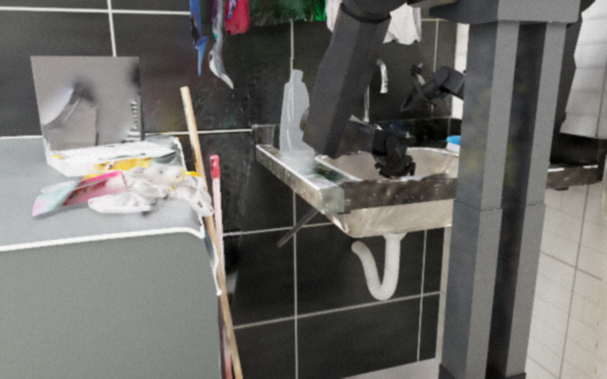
the rectangular panel at (97, 124) depth value (cm): 112
distance from camera to point (469, 252) (cm): 83
lens-to-blue cloth at (194, 21) distance (cm): 115
farther item, point (431, 161) vs point (351, 67): point (431, 161)
depth at point (44, 289) (cm): 77
real distance the blue cloth at (194, 21) to the rectangular panel at (97, 124) (cm): 34
farther object (point (214, 22) | point (203, 287)): point (214, 22)
